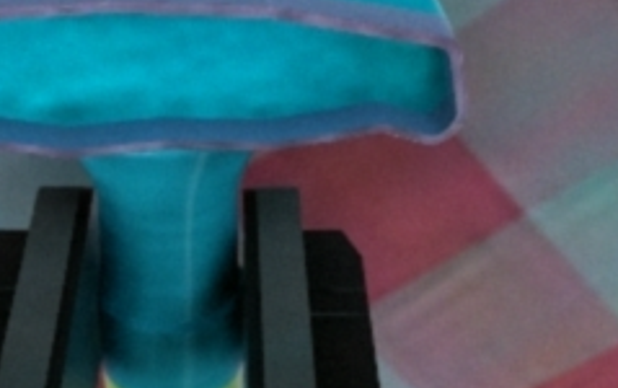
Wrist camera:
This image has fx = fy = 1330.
The z-distance from the camera to point (394, 45) is 14 cm.
The distance between the lens and point (236, 342) is 16 cm.
Looking through the camera, point (427, 76) is about 14 cm away.
Measured from the camera, point (1, 265) is 15 cm away.
Between point (91, 205) and point (389, 342), the more distant from the lens is point (389, 342).
The estimated depth of point (585, 166) from the camera is 18 cm.
